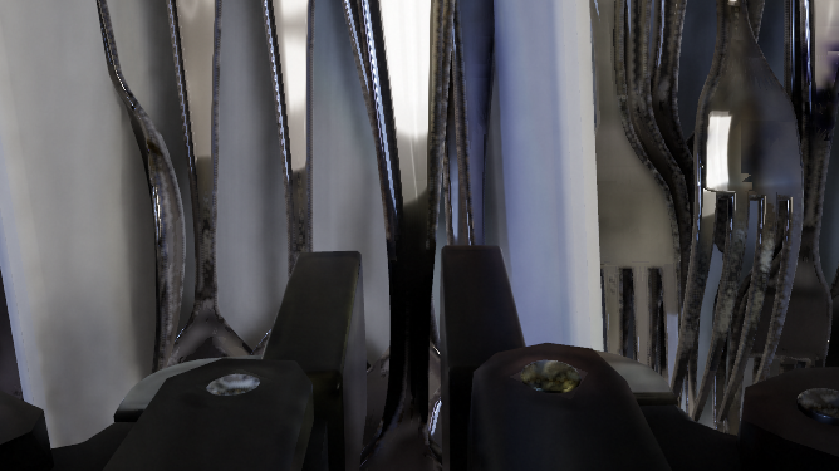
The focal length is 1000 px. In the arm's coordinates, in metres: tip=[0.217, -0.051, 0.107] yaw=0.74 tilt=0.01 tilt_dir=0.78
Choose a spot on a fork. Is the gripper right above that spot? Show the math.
Fork: pixel (741, 138)
Where the gripper would land: (403, 180)
Gap right in the image ≈ 0.062 m
Gap up in the image ≈ 0.010 m
Image right, in the arm's axes = (cos(yaw), sin(yaw)) = (cos(0.74), sin(0.74)) = (0.738, 0.674)
Image up, in the arm's axes = (-sin(yaw), cos(yaw)) = (-0.674, 0.738)
Move = gap right × image right + gap up × image up = 0.062 × (0.738, 0.674) + 0.010 × (-0.674, 0.738) = (0.039, 0.049) m
New position = tip + move = (0.217, -0.051) + (0.039, 0.049) = (0.256, -0.002) m
Distance to move = √(0.039² + 0.049²) = 0.063 m
Lined up (within 0.02 m)? 0.063 ≥ 0.02, so no
